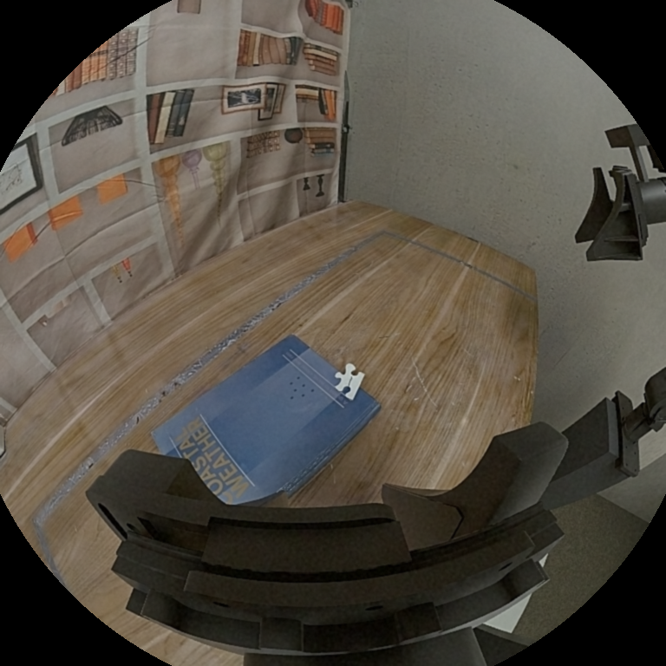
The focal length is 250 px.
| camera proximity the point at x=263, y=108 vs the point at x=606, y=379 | the point at x=263, y=108 |
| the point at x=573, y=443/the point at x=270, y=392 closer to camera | the point at x=270, y=392 |
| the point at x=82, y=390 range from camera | 0.286 meters |
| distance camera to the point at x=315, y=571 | 0.023 meters |
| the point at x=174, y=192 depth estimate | 0.393 meters |
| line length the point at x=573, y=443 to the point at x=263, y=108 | 1.067 meters |
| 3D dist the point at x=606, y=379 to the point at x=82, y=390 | 1.548 meters |
